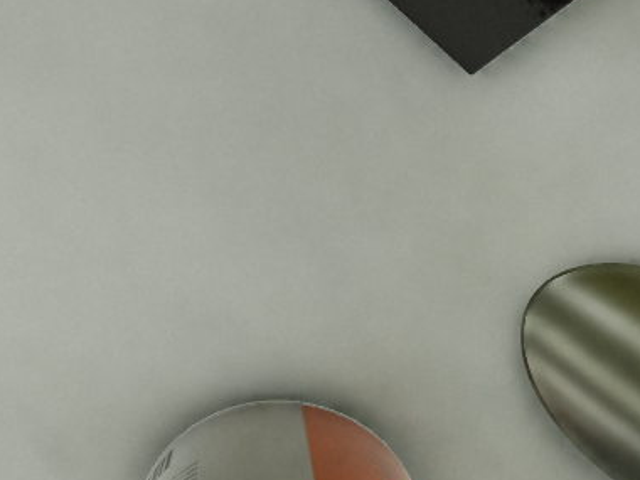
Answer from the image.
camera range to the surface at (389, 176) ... 161 millimeters
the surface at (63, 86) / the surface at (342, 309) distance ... 71 millimeters
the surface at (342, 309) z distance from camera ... 164 millimeters
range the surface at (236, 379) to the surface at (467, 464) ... 54 millimeters
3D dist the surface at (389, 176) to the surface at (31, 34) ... 75 millimeters
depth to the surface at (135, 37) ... 152 millimeters
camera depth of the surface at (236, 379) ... 165 millimeters
